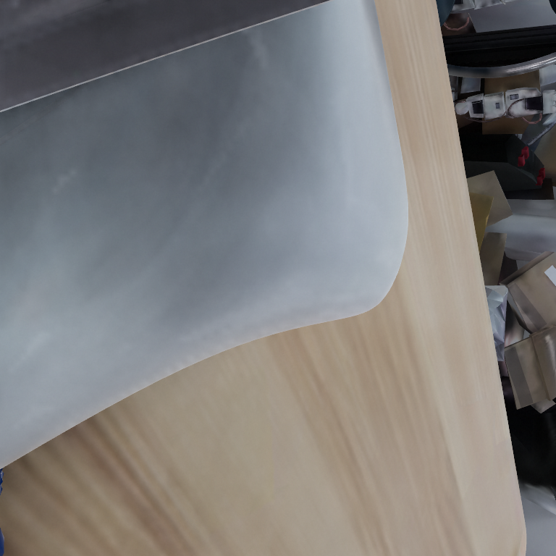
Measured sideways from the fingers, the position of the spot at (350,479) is two centimetres to the right.
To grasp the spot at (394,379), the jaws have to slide right.
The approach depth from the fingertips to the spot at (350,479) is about six centimetres.
